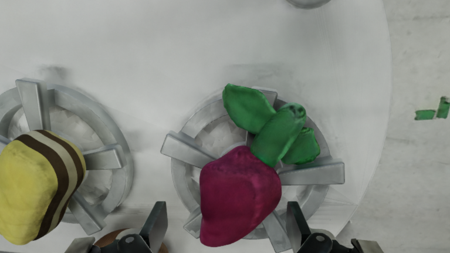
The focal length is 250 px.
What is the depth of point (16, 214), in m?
0.174
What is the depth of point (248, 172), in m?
0.161
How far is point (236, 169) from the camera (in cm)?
16.2
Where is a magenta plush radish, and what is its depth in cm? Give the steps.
Location: (239, 201)
Edges: (238, 240), (274, 109)
Span in the image = √((274 − 238)² + (240 − 109)²) = 136 px
Real span ≈ 9.1 cm
Distance = focal length × real span / span in the image = 250 × 9.1 / 136 = 16.7 cm
